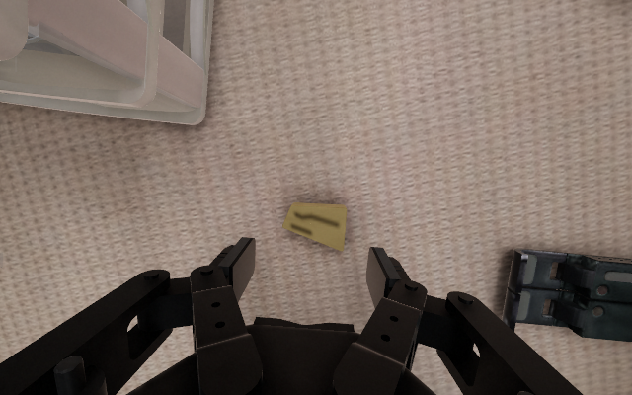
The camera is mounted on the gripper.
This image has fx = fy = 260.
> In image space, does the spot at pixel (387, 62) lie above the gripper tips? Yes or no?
yes
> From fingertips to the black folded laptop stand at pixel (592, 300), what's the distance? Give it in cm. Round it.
21
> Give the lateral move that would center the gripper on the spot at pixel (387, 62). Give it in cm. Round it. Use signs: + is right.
+5
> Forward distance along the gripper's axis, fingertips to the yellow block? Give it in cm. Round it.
4
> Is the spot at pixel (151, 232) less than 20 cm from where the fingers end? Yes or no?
yes
